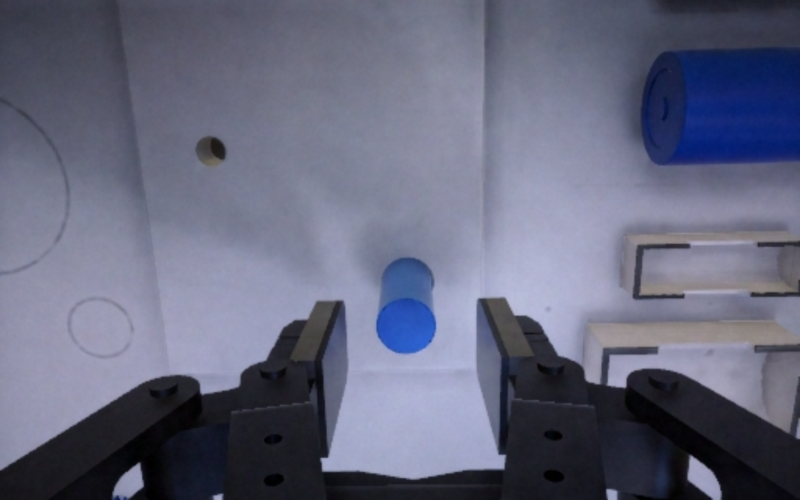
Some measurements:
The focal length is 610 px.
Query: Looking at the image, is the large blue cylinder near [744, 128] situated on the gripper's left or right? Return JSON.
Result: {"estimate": "right"}
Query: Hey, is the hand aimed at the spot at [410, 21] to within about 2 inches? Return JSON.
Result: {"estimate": false}
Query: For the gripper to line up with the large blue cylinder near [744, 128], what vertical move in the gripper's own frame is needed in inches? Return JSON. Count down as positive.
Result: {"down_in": -2.0}
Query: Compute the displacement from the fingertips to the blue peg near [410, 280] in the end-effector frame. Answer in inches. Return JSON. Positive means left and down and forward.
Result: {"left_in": 0.0, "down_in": -0.3, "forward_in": 1.0}
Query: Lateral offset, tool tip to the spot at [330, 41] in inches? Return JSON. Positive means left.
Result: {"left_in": 0.9}
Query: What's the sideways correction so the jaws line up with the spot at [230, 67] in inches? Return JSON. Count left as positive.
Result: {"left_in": 2.1}
